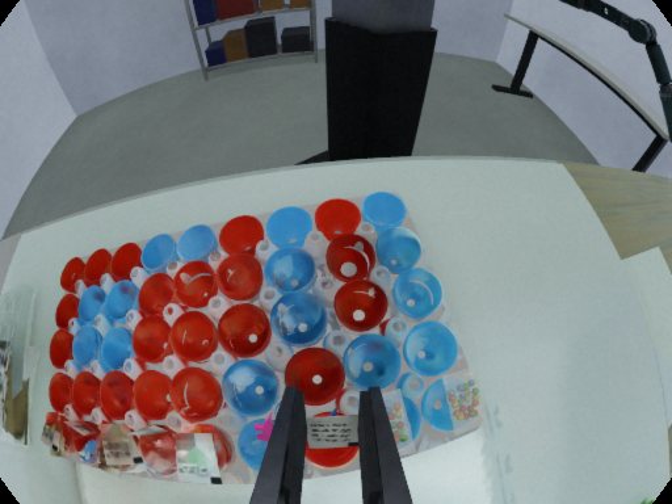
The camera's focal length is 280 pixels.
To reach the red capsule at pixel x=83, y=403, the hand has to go left.
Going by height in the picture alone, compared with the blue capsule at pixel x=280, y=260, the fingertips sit lower.
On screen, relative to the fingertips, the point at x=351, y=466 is lower.
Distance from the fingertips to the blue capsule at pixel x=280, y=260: 4 in.
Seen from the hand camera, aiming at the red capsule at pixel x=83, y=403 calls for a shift down.
